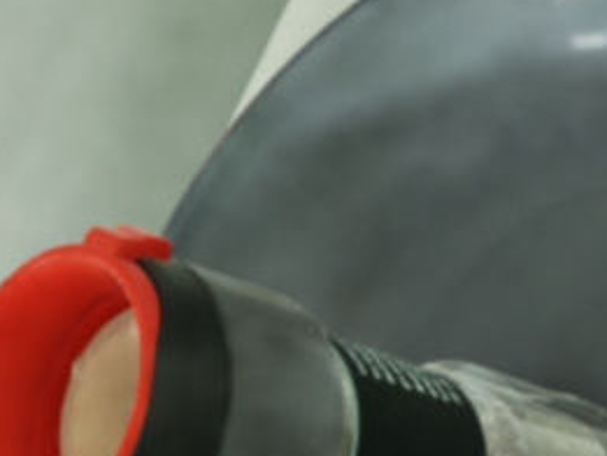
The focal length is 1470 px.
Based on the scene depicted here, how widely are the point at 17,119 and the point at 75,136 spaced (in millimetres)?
19

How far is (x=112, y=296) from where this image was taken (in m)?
0.20

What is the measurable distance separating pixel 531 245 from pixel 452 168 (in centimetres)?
2.4

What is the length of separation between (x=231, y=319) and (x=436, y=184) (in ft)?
0.40

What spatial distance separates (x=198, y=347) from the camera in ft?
0.59

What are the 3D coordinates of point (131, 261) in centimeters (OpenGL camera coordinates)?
(-2.1, -0.4, -18.6)

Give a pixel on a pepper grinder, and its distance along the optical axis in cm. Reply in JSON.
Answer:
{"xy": [175, 382], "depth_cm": 17.6}

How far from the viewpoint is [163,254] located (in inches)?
7.46

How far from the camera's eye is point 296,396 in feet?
0.62

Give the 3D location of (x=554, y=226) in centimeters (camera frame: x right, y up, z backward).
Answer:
(4.9, 0.0, -28.6)

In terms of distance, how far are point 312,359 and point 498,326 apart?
0.10m

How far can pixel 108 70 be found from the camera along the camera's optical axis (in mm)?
421

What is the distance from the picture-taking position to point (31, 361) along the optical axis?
0.20 m

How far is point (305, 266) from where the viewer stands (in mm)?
308

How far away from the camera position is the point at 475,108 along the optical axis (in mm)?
292
